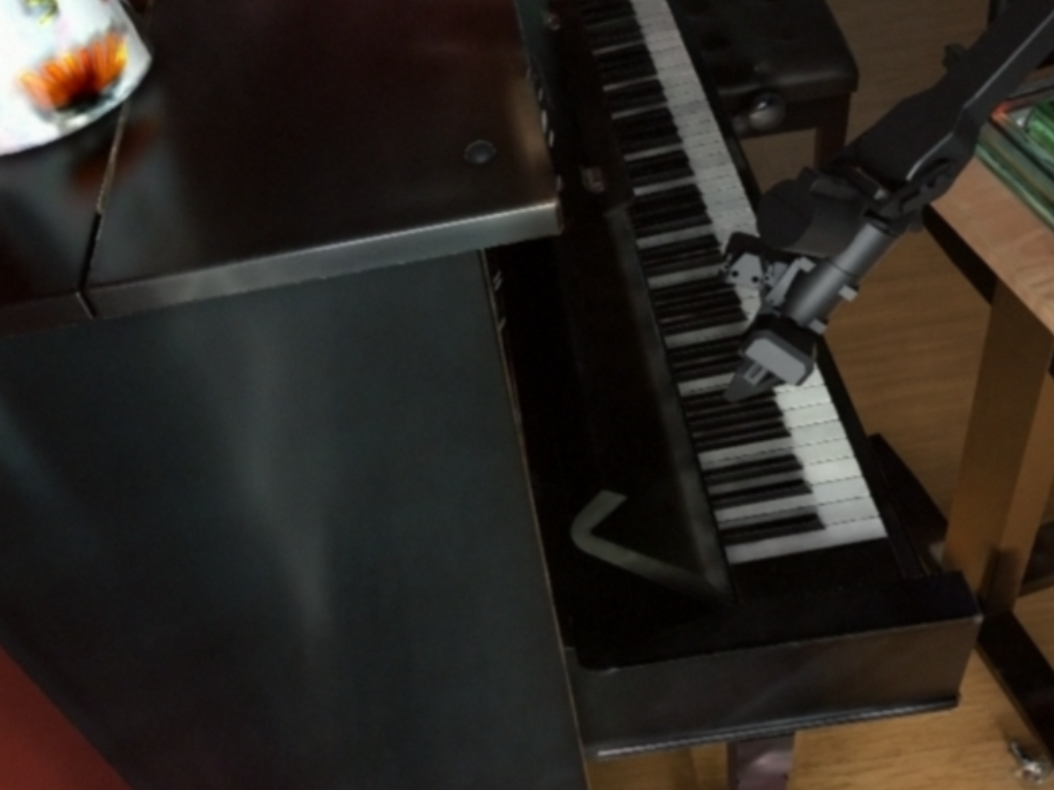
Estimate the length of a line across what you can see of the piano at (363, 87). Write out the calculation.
Real size ≈ 21.6 cm
Edges: (123, 132), (527, 57)
Apparent size = sqrt((527 - 123)^2 + (132 - 57)^2) = 411 px
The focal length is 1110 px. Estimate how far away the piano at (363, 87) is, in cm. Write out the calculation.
Distance from the camera = focal length * real size / apparent size = 1110 * 21.6 / 411 = 58.3 cm
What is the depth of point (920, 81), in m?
2.654
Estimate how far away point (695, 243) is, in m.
1.269
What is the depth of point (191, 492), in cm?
63.5
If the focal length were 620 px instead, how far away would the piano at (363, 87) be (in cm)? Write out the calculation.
Distance from the camera = focal length * real size / apparent size = 620 * 21.6 / 411 = 32.6 cm
